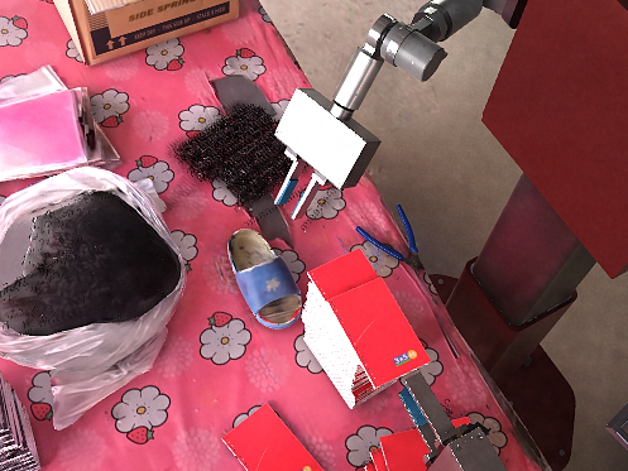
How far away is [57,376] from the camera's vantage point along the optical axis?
3.583 ft

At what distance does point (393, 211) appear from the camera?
2.33 metres

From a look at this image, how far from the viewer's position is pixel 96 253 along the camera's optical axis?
1.15m

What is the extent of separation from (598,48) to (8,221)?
883 millimetres

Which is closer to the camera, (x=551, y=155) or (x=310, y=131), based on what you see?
(x=551, y=155)

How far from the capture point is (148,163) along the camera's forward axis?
4.426 feet

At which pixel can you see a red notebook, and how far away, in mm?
(291,459), 1115 mm

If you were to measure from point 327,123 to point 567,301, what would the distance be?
47.5 centimetres

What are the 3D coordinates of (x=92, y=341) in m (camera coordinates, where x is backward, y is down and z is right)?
(-1.101, 0.145, -0.303)

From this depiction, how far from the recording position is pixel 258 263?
125.7 centimetres

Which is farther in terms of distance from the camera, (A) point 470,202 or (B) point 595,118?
(A) point 470,202

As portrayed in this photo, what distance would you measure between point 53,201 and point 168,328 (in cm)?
26.8

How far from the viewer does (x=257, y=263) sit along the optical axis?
125.7cm

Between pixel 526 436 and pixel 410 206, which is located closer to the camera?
pixel 526 436

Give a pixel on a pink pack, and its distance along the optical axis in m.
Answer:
(92, 138), 1.340 m

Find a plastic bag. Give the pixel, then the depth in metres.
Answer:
[100, 349], 1.107 metres

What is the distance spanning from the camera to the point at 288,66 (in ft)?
4.86

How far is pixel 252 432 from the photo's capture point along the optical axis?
1.13 meters

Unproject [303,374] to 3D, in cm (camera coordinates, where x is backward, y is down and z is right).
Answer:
(-118.3, 20.5, -1.5)

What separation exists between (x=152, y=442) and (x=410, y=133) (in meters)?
1.58
